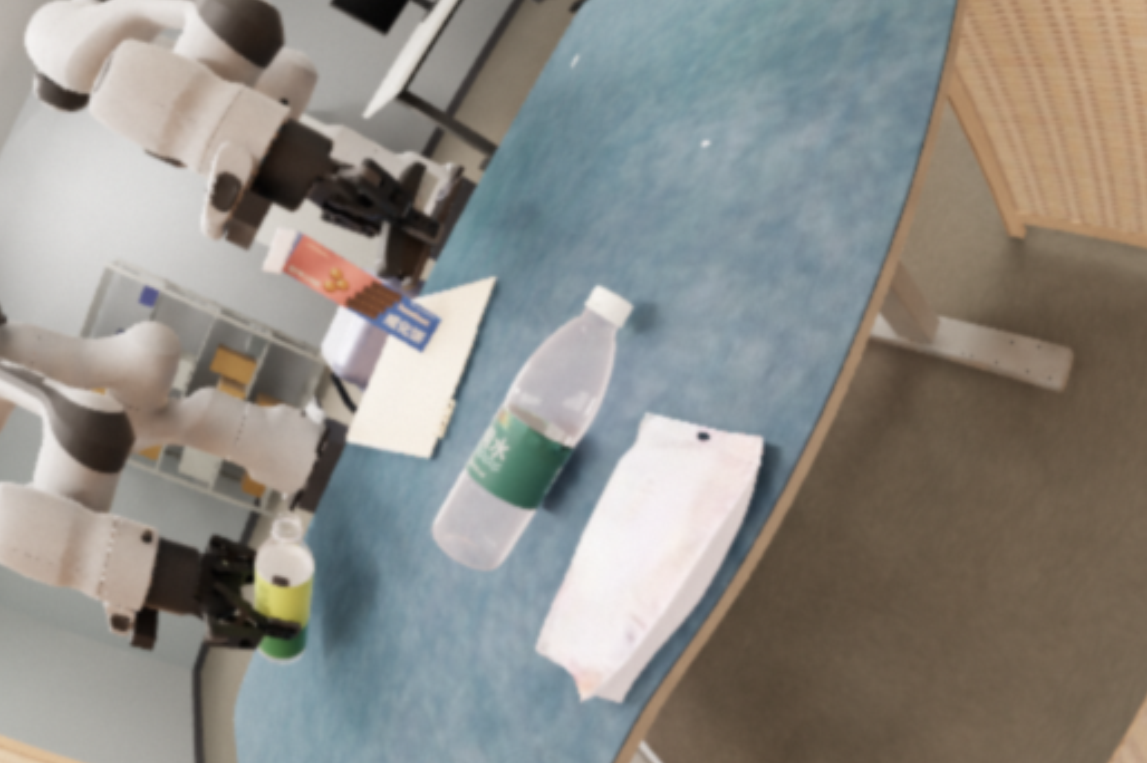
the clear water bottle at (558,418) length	20.4 cm
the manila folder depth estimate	74.9 cm
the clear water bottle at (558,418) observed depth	41.3 cm
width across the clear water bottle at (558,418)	5.9 cm
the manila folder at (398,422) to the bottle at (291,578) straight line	25.2 cm
